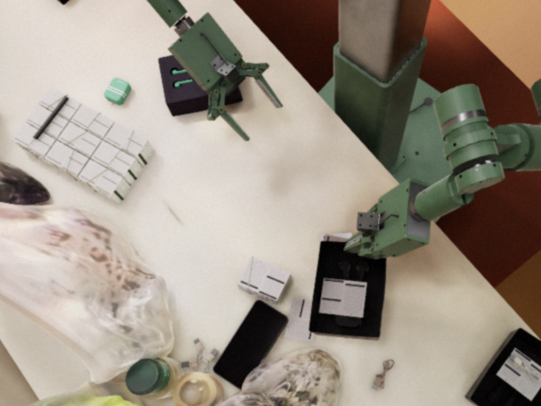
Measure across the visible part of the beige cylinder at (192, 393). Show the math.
True size ≈ 9.8 cm
Endpoints: (172, 393), (224, 393)
Size in the image = 224 − 172 = 52 px
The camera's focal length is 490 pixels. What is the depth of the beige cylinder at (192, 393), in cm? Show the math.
Depth = focal length × true size ÷ size in the image = 490 × 9.8 ÷ 52 = 92.3 cm
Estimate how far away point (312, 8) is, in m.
2.035
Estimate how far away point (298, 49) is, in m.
1.994
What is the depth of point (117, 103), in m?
1.116
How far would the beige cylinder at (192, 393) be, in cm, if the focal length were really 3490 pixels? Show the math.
Depth = focal length × true size ÷ size in the image = 3490 × 9.8 ÷ 52 = 657.7 cm
